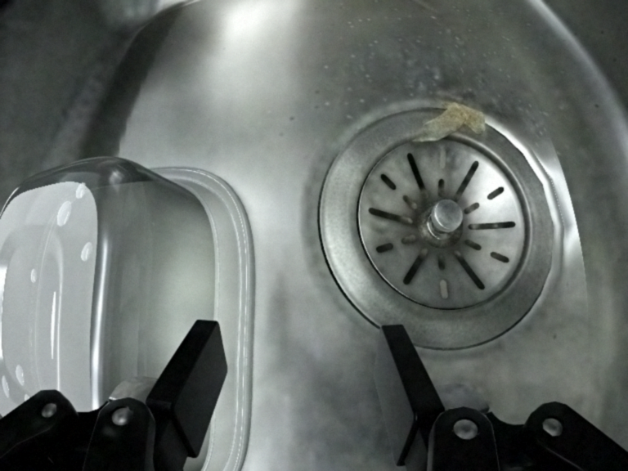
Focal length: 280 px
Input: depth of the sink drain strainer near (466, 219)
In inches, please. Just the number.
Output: 5
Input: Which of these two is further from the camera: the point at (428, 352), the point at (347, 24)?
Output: point at (347, 24)
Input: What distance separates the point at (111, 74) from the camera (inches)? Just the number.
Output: 7
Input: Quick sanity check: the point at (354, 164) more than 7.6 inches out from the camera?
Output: No
